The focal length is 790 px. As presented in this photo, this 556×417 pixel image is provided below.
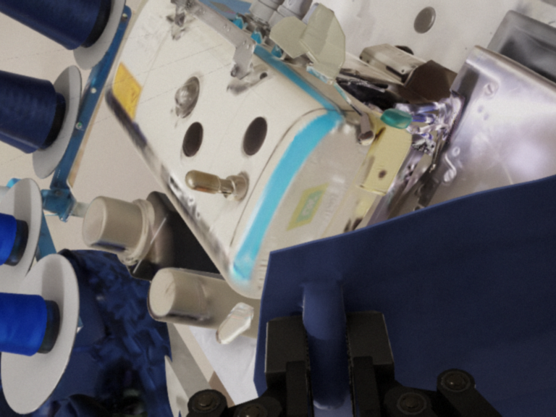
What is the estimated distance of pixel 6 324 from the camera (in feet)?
2.136

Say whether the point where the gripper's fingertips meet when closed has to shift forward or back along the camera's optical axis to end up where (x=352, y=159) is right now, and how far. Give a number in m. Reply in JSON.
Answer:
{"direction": "forward", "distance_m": 0.271}

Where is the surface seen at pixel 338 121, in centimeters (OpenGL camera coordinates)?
(3.4, 4.9, -44.3)

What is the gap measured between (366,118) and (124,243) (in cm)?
25.0

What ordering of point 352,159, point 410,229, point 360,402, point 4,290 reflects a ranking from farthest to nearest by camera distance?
point 4,290 > point 352,159 > point 410,229 > point 360,402

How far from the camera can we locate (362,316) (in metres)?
0.171

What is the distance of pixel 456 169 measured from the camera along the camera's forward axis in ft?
1.665

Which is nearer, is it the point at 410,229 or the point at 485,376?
the point at 410,229

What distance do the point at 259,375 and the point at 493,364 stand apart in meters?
0.067

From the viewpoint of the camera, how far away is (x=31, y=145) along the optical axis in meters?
0.853

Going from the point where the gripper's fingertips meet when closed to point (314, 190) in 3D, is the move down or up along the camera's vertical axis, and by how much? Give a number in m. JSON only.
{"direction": "up", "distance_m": 0.037}

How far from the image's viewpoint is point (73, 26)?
815 millimetres

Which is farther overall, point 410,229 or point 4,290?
point 4,290

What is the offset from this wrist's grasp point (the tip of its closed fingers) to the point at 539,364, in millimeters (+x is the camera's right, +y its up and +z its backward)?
(62, -17, -36)

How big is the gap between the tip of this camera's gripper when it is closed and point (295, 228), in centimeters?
27.7

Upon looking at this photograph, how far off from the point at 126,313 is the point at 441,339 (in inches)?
29.30

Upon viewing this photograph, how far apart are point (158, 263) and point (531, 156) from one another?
0.997ft

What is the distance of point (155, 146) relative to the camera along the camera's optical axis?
1.864 feet

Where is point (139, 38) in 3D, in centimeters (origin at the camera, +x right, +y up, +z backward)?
(-11.0, 13.5, -63.4)

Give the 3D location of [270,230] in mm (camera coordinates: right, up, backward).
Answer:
(-4, -13, -450)

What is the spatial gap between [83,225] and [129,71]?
128mm

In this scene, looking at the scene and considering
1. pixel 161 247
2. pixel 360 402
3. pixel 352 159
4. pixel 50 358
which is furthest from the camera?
pixel 50 358

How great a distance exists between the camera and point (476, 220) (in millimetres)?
177

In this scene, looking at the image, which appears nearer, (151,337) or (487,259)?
(487,259)

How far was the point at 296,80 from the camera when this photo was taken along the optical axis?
0.481 meters

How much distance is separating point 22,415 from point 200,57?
1.574 feet

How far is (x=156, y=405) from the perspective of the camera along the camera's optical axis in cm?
84.8
